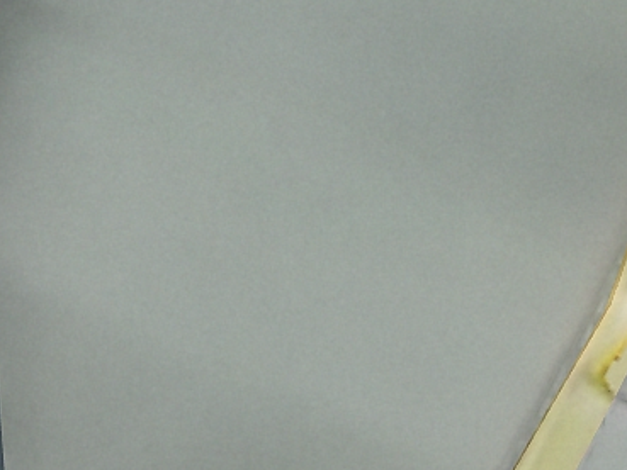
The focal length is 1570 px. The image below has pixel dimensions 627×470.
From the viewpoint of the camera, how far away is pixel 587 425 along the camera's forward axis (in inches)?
7.21

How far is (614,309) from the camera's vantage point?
0.179m

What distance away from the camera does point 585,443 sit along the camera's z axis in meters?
0.184

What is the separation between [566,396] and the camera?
0.182m

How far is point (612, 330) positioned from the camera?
0.179m

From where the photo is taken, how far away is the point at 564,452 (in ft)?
0.604
